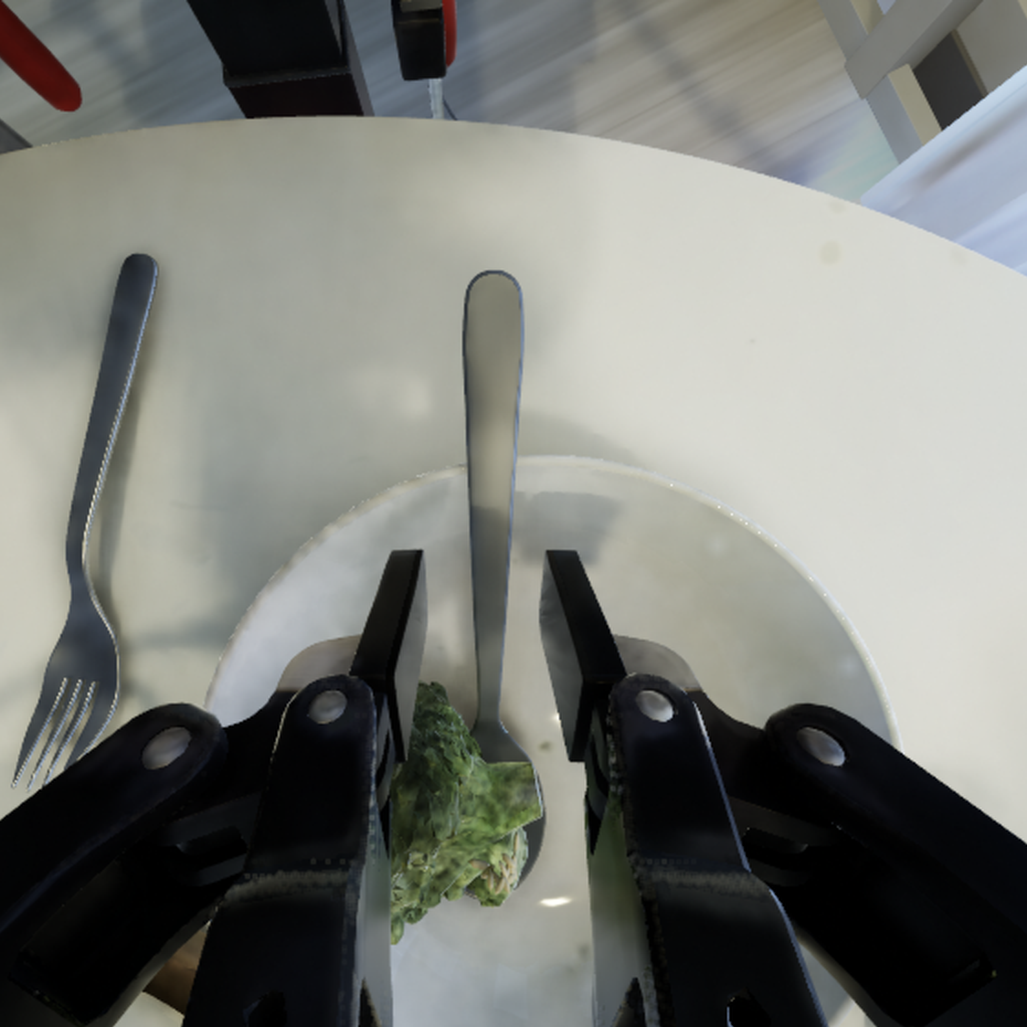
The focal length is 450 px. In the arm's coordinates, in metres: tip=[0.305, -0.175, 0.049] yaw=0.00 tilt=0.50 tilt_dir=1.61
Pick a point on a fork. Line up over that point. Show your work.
Fork: at (84, 640)
Going straight down, the gripper lands at: (482, 577)
Gap right in the image ≈ -0.148 m
Gap up in the image ≈ -0.031 m
Image right, in the arm's axes = (cos(yaw), sin(yaw)) = (cos(0.00), sin(0.00)) = (1.000, 0.000)
Image up, in the arm's axes = (-sin(yaw), cos(yaw)) = (0.000, 1.000)
Move = gap right * image right + gap up * image up = -0.148 * (1.000, 0.000) + (-0.031) * (0.000, 1.000) = (-0.148, -0.031) m
New position = tip + move = (0.305, -0.175) + (-0.148, -0.031) = (0.157, -0.206) m
Distance to move = sqrt((-0.148)^2 + (-0.031)^2) = 0.151 m
Lined up before moving (within 0.02 m)? 0.151 >= 0.02, so no
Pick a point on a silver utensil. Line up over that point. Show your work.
Silver utensil: at (488, 483)
Going straight down, the gripper lands at: (482, 577)
Gap right in the image ≈ 0.002 m
Gap up in the image ≈ 0.024 m
Image right, in the arm's axes = (cos(yaw), sin(yaw)) = (cos(0.00), sin(0.00)) = (1.000, 0.000)
Image up, in the arm's axes = (-sin(yaw), cos(yaw)) = (0.000, 1.000)
Move = gap right * image right + gap up * image up = 0.002 * (1.000, 0.000) + 0.024 * (0.000, 1.000) = (0.002, 0.024) m
New position = tip + move = (0.305, -0.175) + (0.002, 0.024) = (0.307, -0.151) m
Distance to move = sqrt(0.002^2 + 0.024^2) = 0.024 m
Lined up before moving (within 0.02 m)? 0.024 >= 0.02, so no
